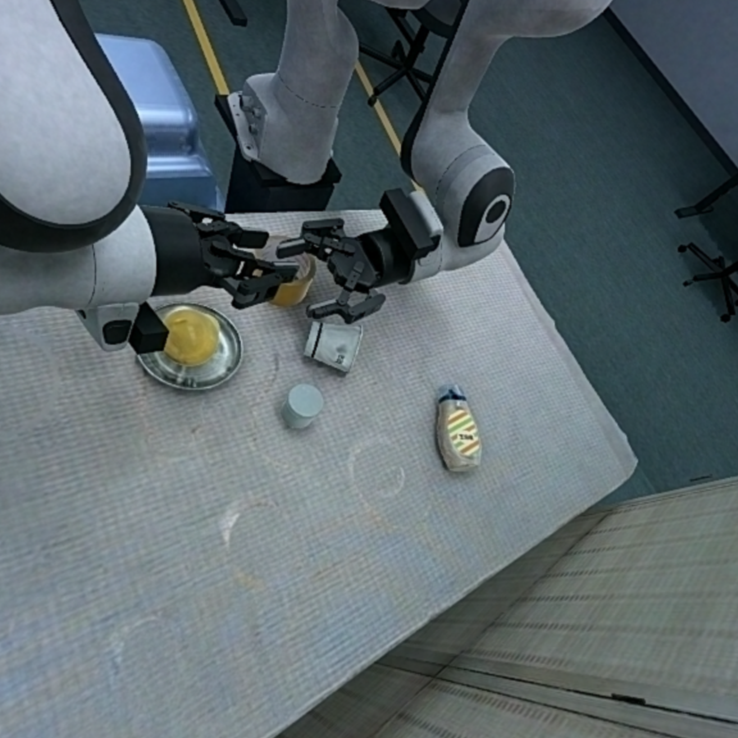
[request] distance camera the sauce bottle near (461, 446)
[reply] 27.3 inches, roughly.
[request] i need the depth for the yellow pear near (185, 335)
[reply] Approximately 22.1 inches.
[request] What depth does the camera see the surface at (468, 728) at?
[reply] I'd say 20.5 inches.
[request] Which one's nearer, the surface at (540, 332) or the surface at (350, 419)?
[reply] The surface at (350, 419) is the nearer one.
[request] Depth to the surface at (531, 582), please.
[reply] Its depth is about 31.6 inches.
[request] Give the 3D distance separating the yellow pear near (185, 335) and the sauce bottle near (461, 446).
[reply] My estimate is 16.9 inches.
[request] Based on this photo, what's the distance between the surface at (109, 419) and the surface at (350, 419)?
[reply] About 12.5 inches apart.
